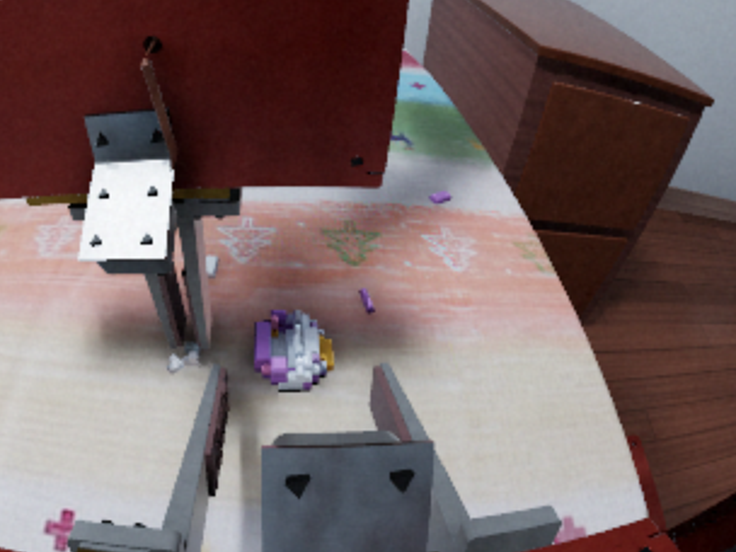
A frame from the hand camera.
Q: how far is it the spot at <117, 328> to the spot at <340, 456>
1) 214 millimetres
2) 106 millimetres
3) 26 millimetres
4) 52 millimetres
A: 1
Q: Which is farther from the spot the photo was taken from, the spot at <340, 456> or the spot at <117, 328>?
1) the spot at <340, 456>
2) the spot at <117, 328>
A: 2
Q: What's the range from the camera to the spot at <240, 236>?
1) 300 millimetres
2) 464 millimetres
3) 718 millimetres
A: 1
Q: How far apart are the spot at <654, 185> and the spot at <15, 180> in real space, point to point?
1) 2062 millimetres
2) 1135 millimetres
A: 2
